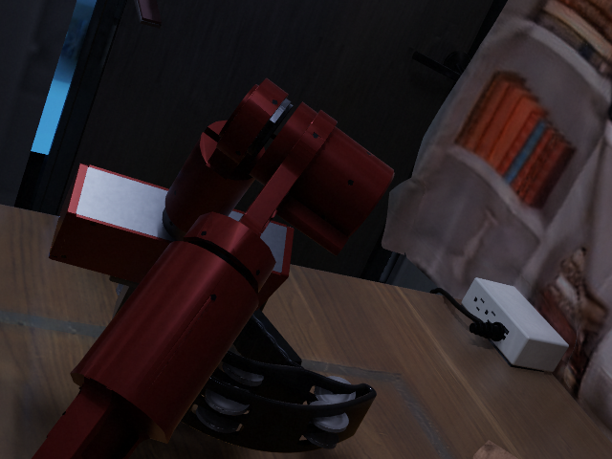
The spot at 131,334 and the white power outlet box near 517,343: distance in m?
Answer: 0.769
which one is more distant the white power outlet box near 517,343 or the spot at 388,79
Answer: spot at 388,79
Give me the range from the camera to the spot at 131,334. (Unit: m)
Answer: 0.458
